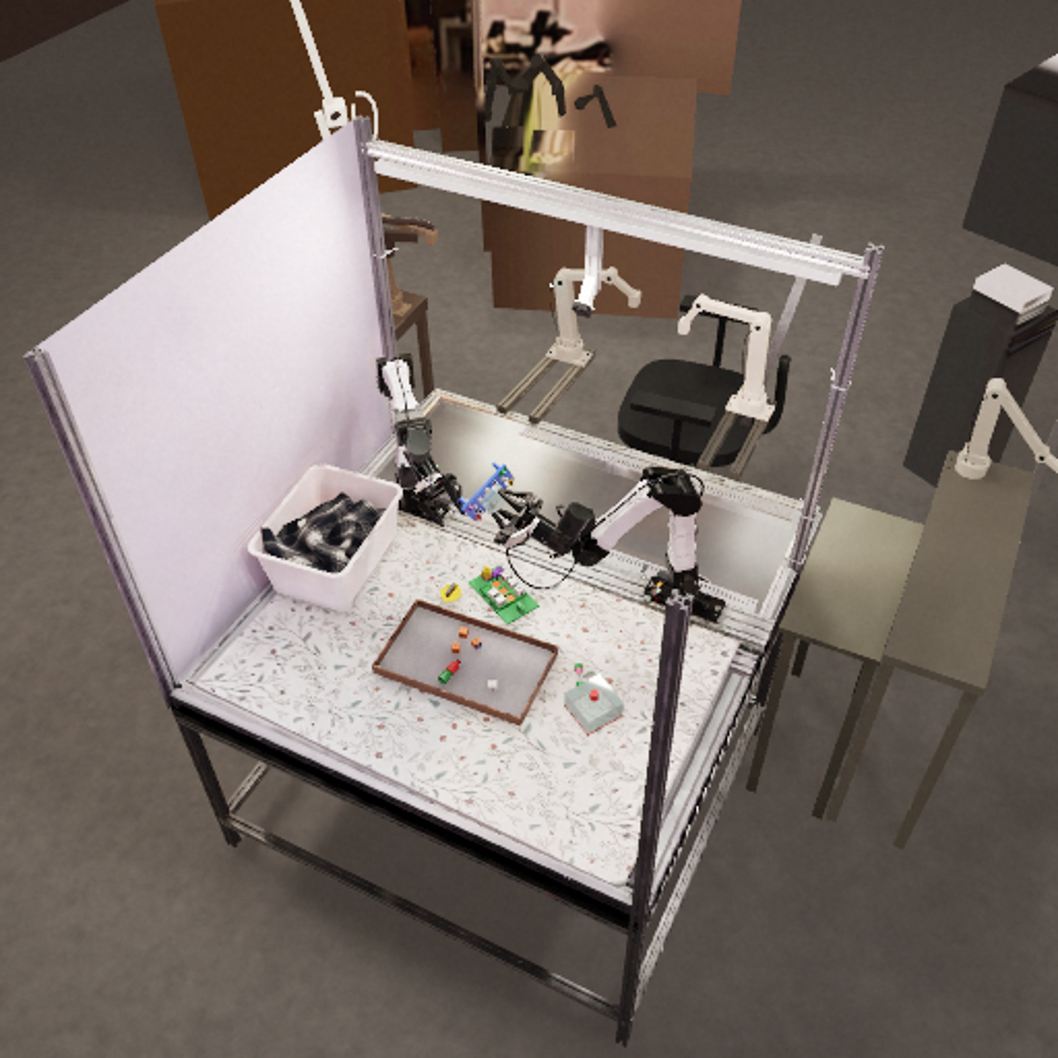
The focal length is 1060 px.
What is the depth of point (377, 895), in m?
2.771
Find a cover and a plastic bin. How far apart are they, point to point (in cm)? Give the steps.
Cover: pixel (594, 695), depth ≈ 239.2 cm
Plastic bin: pixel (317, 490), depth ≈ 283.0 cm
Difference across the image ≈ 86.1 cm
Depth difference = 283.0 - 239.2 = 43.8 cm
Total distance = √(difference across the image² + depth difference²) = √(86.1² + 43.8²) = 96.6 cm
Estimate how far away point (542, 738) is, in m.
2.399
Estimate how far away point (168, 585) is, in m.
2.422
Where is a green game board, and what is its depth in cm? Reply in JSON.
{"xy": [525, 602], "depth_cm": 267.5}
